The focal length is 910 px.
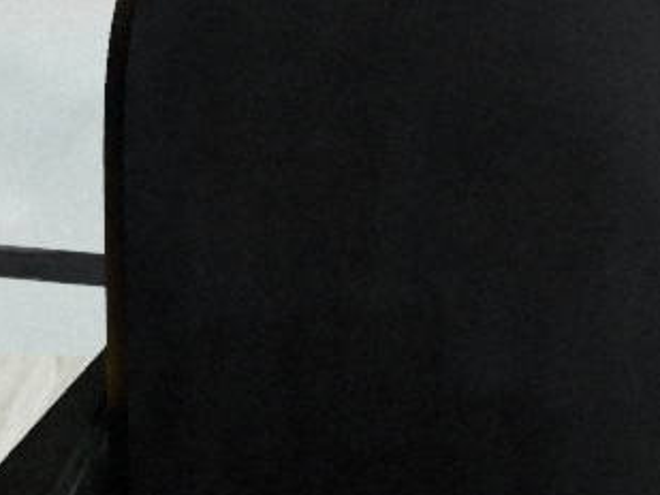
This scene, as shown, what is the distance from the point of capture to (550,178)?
0.247 ft

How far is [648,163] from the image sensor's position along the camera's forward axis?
7.5 centimetres

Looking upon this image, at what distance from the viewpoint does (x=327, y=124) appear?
76 millimetres

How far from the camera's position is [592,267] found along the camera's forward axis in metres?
0.08

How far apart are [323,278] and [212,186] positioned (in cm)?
1.2

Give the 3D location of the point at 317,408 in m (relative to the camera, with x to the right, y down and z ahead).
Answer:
(-0.001, 0.013, 0.078)

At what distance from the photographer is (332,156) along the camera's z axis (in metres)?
0.08

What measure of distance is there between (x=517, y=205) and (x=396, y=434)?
0.02 m

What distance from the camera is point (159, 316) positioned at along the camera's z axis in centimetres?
7.8

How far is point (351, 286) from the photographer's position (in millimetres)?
77

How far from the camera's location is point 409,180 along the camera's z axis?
0.08 m

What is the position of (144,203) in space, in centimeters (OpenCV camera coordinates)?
(-1.6, -0.4, 7.8)

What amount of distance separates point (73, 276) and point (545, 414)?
4.716ft

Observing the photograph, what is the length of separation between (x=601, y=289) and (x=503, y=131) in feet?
0.05
